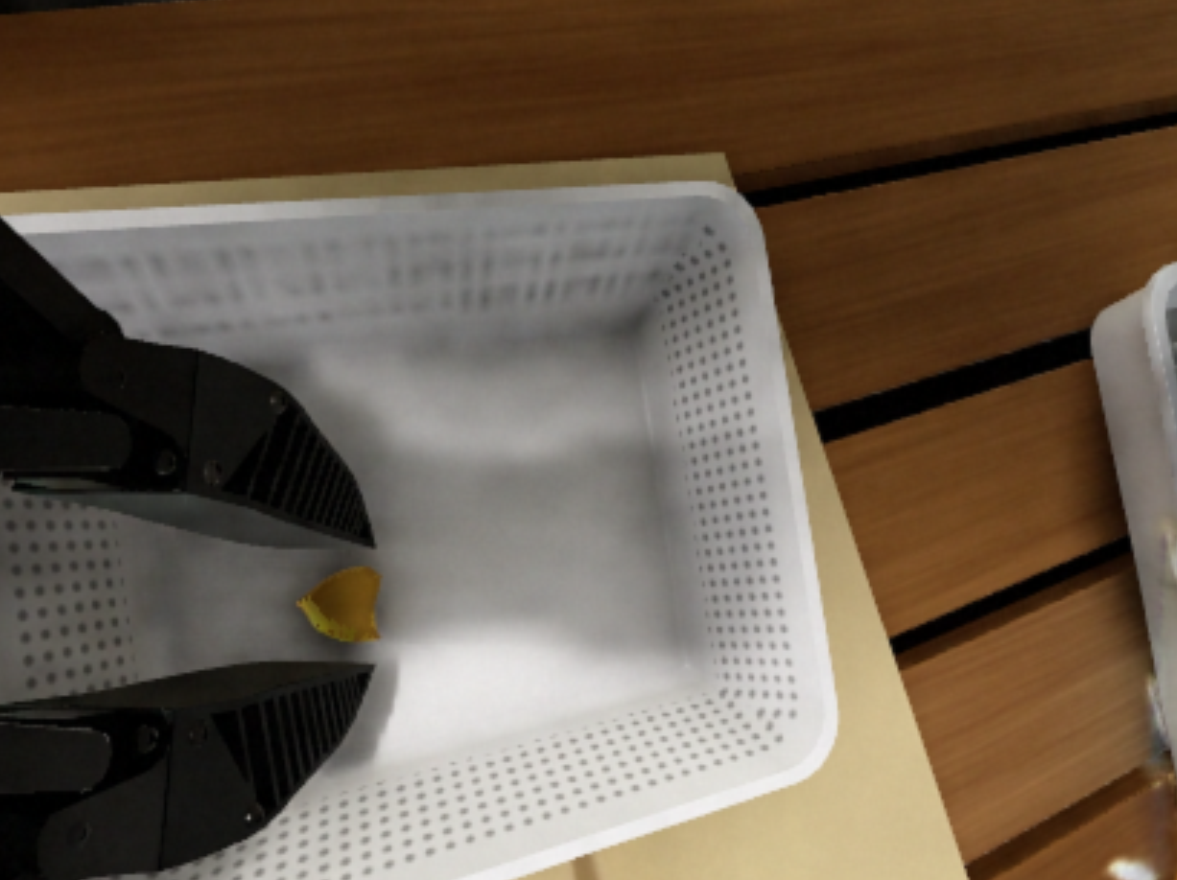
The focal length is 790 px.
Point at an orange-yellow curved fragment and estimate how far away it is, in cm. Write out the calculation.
Position in the image: (335, 605)
Edges: (297, 603), (376, 603)
Size in pixels = 376 − 297 = 79 px
Physical size ≈ 1.7 cm
Depth = focal length × physical size / size in pixels = 790 × 1.7 / 79 = 17.0 cm
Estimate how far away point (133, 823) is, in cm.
10.4
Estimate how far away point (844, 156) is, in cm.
25.3
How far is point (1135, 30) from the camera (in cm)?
29.7
